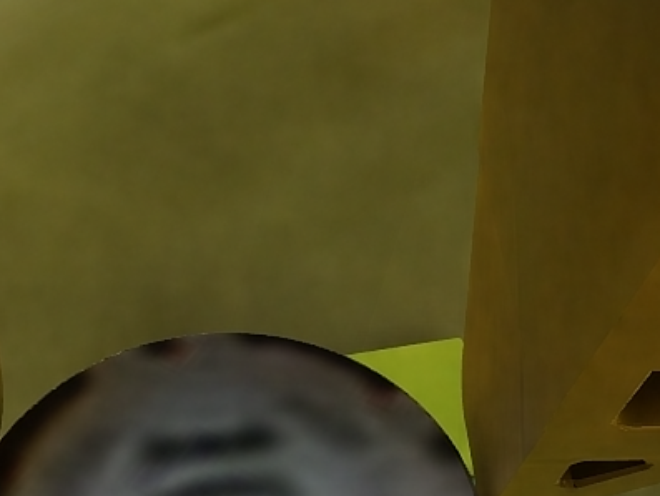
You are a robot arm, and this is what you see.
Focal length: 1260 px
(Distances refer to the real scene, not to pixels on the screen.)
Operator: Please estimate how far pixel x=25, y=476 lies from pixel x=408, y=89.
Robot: 17.0 centimetres
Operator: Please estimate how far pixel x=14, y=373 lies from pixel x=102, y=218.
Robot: 3.6 centimetres
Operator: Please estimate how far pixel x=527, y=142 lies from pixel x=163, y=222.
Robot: 15.0 centimetres
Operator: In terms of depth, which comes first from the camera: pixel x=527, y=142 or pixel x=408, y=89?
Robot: pixel x=527, y=142
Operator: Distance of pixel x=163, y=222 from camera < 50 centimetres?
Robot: yep
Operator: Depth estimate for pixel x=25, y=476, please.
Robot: 9.8 centimetres
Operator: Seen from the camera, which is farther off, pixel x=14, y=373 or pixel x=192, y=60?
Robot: pixel x=192, y=60
